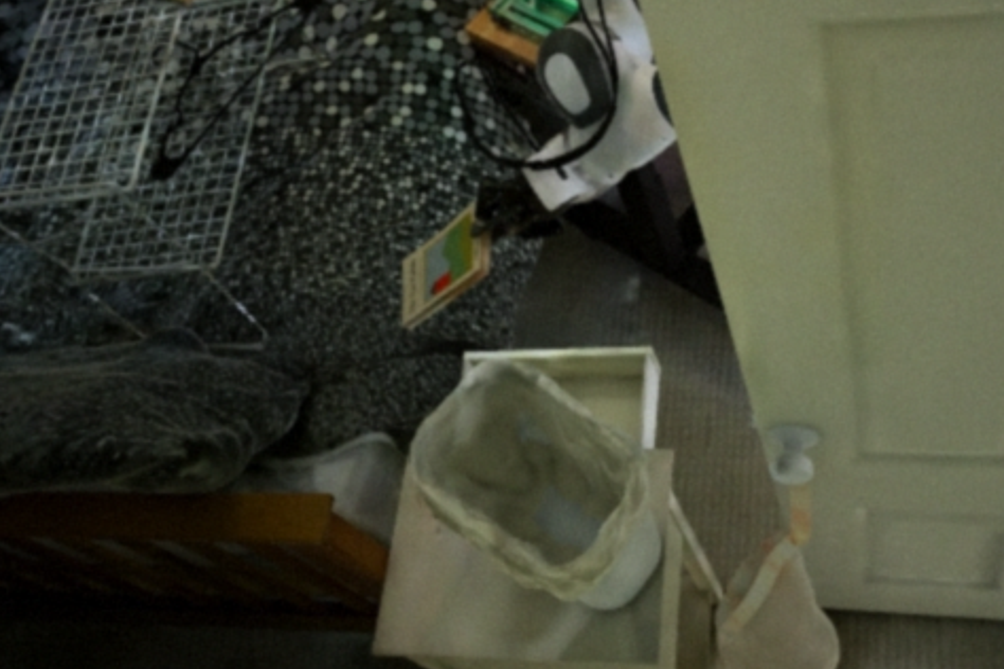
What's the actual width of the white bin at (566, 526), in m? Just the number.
0.20
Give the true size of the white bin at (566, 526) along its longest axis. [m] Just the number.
0.35
